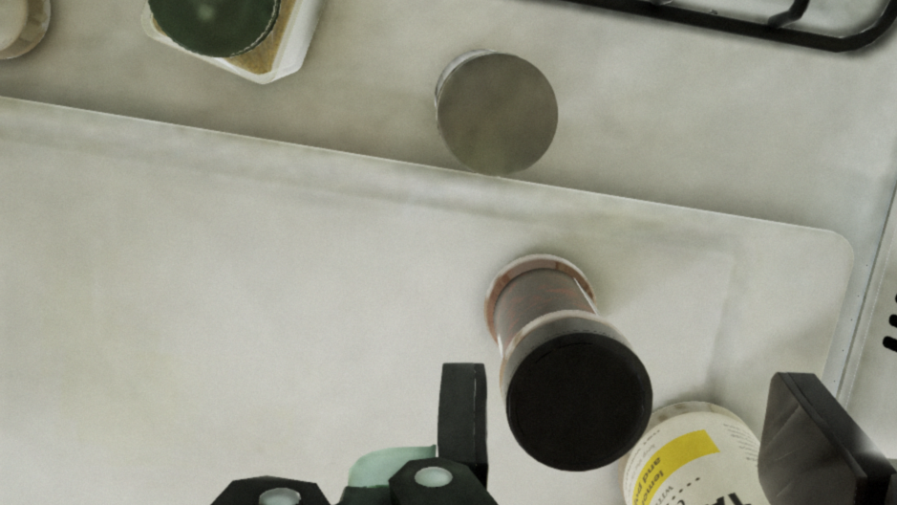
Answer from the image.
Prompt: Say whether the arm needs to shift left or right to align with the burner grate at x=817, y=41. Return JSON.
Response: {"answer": "right"}

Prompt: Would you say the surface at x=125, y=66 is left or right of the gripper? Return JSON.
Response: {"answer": "left"}

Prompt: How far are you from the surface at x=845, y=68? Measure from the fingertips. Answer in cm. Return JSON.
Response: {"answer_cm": 33.9}

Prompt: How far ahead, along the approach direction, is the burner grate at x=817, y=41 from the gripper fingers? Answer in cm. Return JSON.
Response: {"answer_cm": 30.0}

